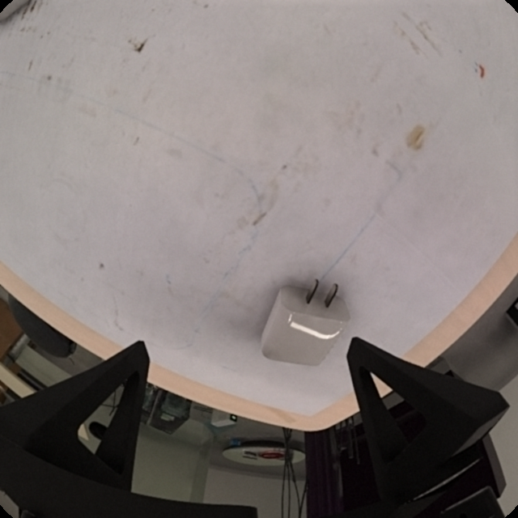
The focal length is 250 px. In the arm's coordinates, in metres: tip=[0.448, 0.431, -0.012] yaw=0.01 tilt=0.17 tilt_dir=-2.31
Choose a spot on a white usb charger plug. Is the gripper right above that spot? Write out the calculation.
White usb charger plug: at (285, 337)
Spot straight below the gripper: (257, 279)
Offset right in the picture ≈ 0.020 m
Offset up in the picture ≈ -0.023 m
Picture right, in the arm's axes = (cos(yaw), sin(yaw)) = (cos(0.01), sin(0.01)) = (1.000, 0.010)
Picture up, in the arm's axes = (-sin(yaw), cos(yaw)) = (-0.010, 1.000)
Move = offset right * picture right + offset up * picture up = 0.020 * (1.000, 0.010) + (-0.023) * (-0.010, 1.000) = (0.020, -0.023) m
New position = tip + move = (0.448, 0.431) + (0.020, -0.023) = (0.468, 0.408) m
Distance to move = sqrt(0.020^2 + (-0.023)^2) = 0.030 m
Lined up (within 0.02 m)? 0.030 >= 0.02, so no
